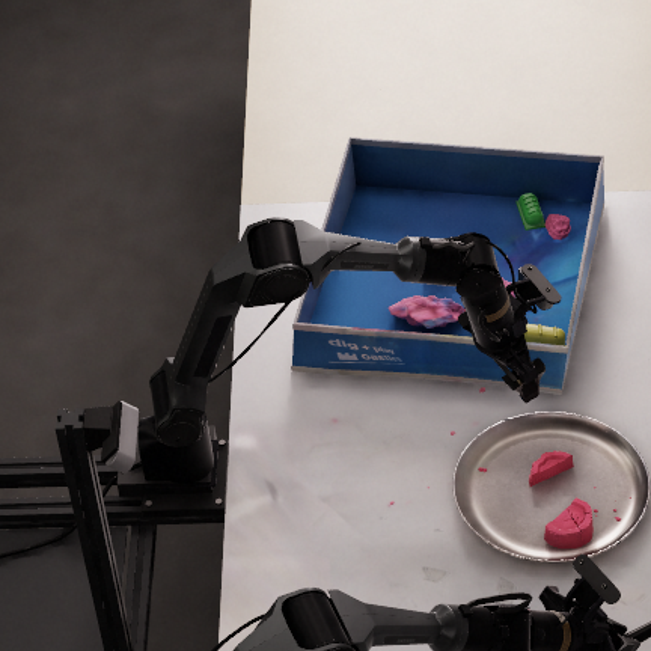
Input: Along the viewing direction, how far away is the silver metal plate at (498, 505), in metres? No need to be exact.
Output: 3.0 m
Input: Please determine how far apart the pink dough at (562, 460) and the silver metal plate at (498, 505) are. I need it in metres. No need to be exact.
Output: 0.1 m
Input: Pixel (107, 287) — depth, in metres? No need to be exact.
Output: 4.4 m
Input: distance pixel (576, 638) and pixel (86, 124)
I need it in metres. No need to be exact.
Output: 2.4 m
